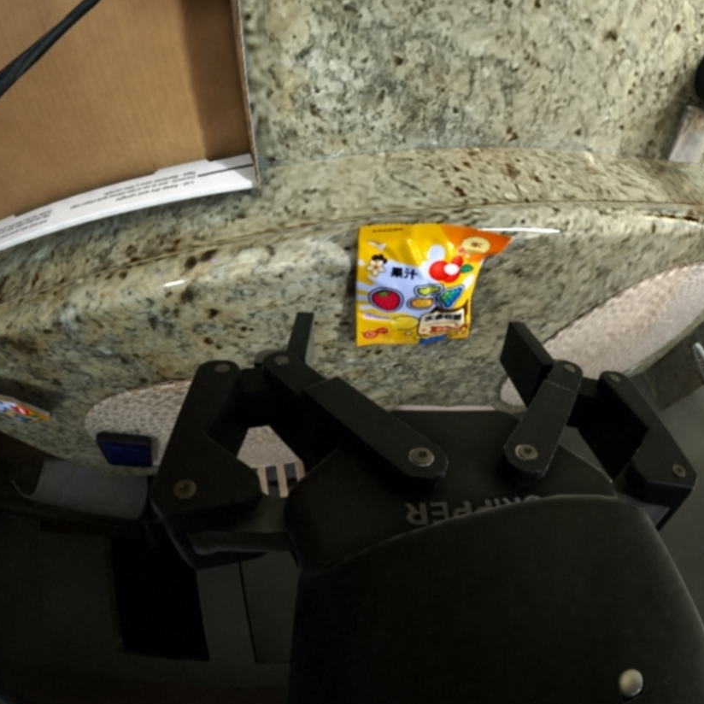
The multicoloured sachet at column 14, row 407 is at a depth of two hundred fifty-two millimetres.
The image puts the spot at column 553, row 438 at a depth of eighty-two millimetres.
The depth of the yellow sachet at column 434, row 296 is two hundred twenty-eight millimetres.
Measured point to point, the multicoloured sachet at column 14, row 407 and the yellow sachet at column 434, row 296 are three hundred eighty-six millimetres apart.
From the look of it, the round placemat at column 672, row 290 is three hundred twenty-seven millimetres from the camera.
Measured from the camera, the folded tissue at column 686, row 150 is two hundred sixty-five millimetres away.
